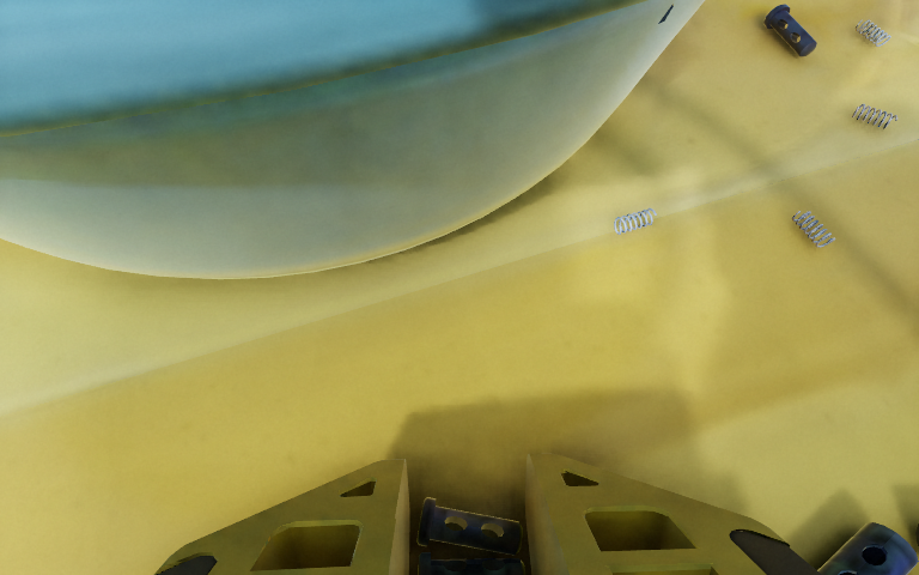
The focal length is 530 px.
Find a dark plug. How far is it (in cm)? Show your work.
Location: (476, 524)
Edge pixels: (420, 520), (522, 537)
Size in pixels = sqrt((522 - 420)^2 + (537 - 520)^2) = 103 px
Physical size ≈ 1.7 cm
Distance from the camera = focal length * physical size / size in pixels = 530 * 1.7 / 103 = 8.7 cm
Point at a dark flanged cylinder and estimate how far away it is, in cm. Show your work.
Location: (780, 13)
Edge pixels: (771, 10), (812, 51)
Size in pixels = sqrt((812 - 771)^2 + (51 - 10)^2) = 58 px
Physical size ≈ 1.8 cm
Distance from the camera = focal length * physical size / size in pixels = 530 * 1.8 / 58 = 16.4 cm
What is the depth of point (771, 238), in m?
0.125
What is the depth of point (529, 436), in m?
0.102
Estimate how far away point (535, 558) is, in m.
0.083
